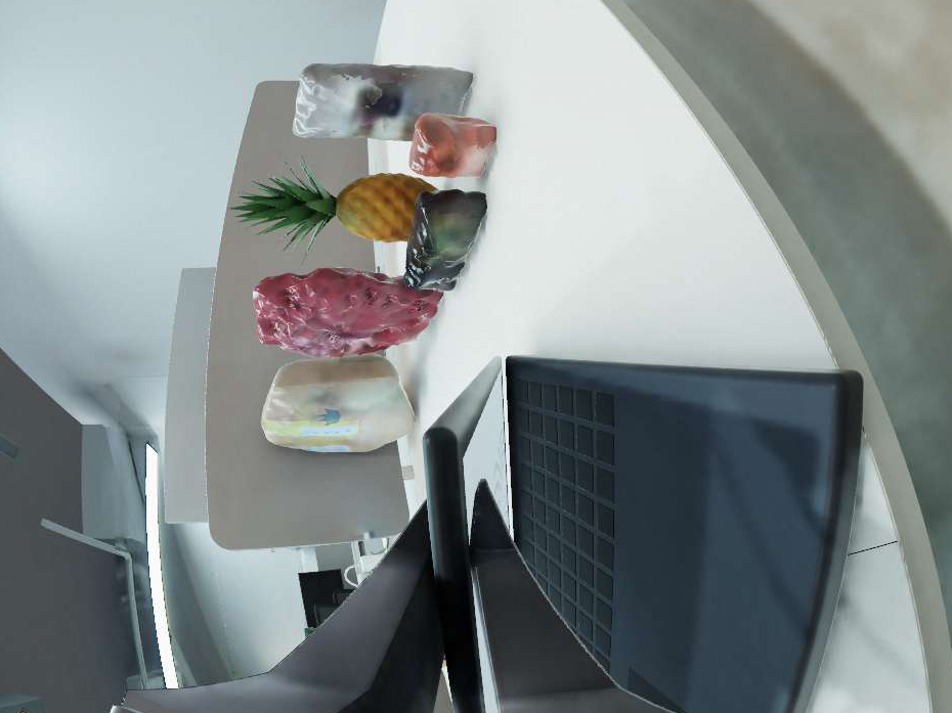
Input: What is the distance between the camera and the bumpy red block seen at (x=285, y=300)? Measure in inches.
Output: Around 18 in
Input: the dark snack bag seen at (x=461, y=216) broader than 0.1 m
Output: No
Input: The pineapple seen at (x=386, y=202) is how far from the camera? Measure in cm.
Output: Around 45 cm
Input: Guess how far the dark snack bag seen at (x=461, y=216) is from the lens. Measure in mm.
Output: Around 389 mm
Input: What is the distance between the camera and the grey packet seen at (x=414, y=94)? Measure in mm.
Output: Around 408 mm
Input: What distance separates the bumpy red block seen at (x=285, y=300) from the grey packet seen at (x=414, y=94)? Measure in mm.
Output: Around 241 mm
